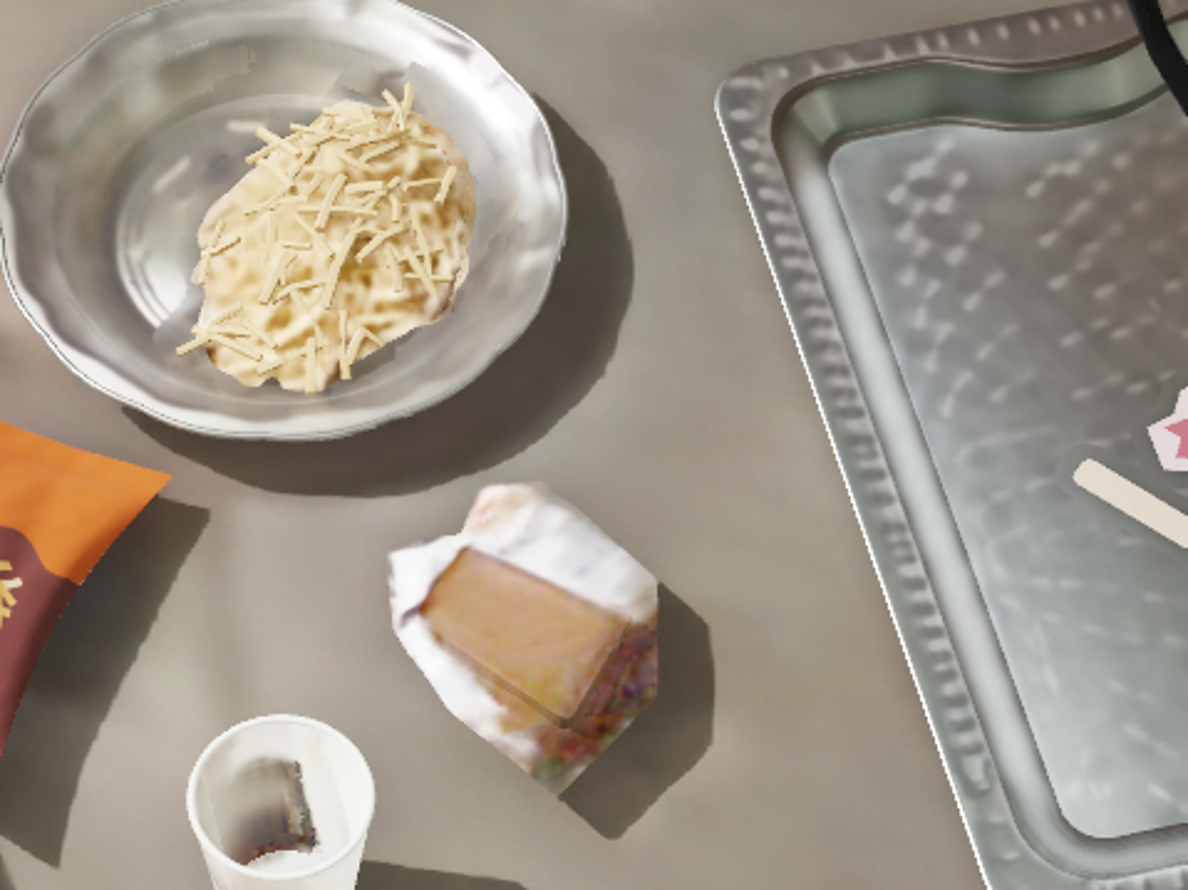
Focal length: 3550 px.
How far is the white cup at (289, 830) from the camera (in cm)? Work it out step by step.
Real size ≈ 4.9 cm
Edges: (206, 860), (374, 801)
Apparent size = √((374 - 206)² + (860 - 801)²) = 178 px
Distance = focal length × real size / apparent size = 3550 × 4.9 / 178 = 97.7 cm
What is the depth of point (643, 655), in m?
1.06
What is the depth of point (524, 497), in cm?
108.7
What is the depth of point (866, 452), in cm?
110.5
